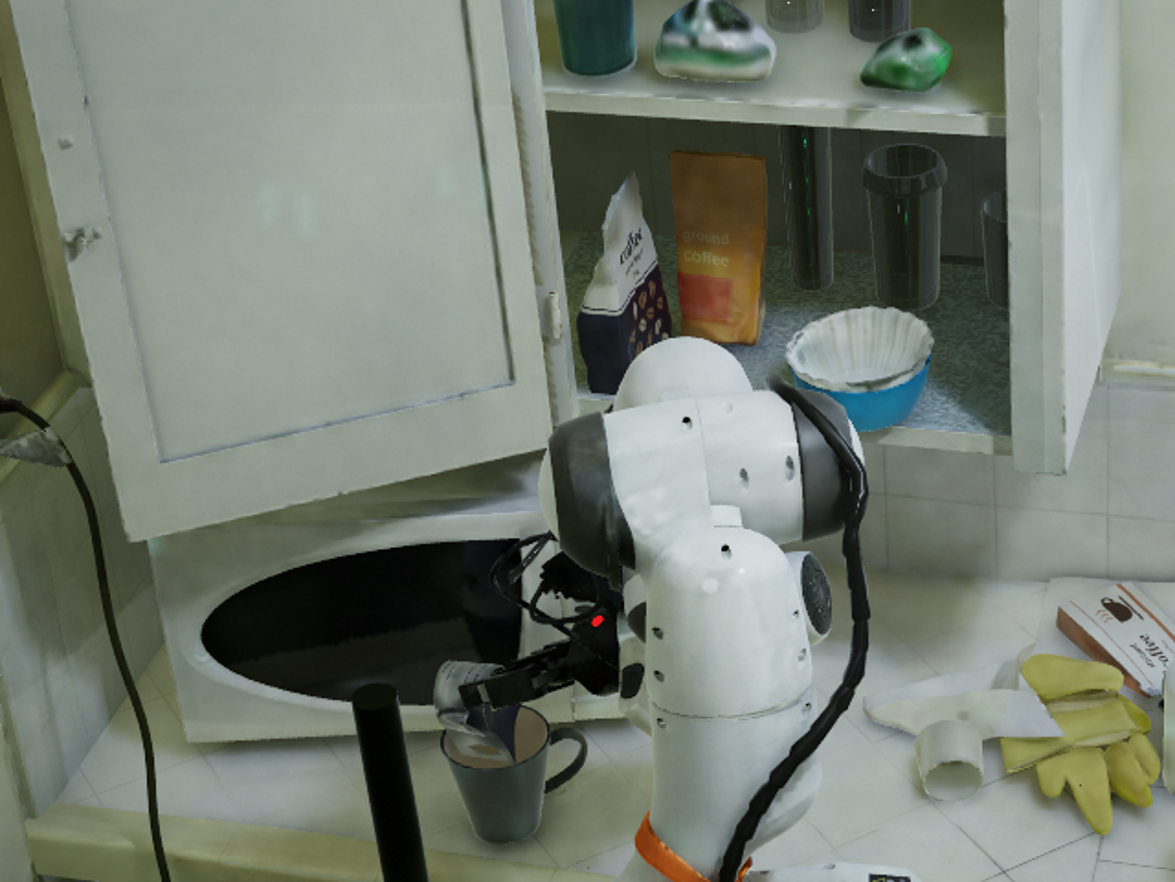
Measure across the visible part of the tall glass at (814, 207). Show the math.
True size ≈ 4.2 cm
Edges: (786, 209), (831, 206)
Size in pixels = √((831 - 786)² + (209 - 206)²) = 45 px
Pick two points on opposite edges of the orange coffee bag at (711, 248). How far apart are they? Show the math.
True size ≈ 8.0 cm
Edges: (677, 248), (765, 248)
Size in pixels = 765 - 677 = 88 px
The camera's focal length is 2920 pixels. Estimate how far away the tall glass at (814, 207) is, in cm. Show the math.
Distance = focal length × true size / size in pixels = 2920 × 4.2 / 45 = 272.5 cm
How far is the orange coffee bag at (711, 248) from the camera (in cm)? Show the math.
Distance = focal length × true size / size in pixels = 2920 × 8.0 / 88 = 265.5 cm
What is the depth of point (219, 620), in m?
2.70
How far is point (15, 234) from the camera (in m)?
2.63
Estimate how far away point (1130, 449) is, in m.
2.81
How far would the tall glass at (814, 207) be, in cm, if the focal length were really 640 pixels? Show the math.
Distance = focal length × true size / size in pixels = 640 × 4.2 / 45 = 59.7 cm
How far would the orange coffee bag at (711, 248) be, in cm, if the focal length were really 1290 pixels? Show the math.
Distance = focal length × true size / size in pixels = 1290 × 8.0 / 88 = 117.3 cm
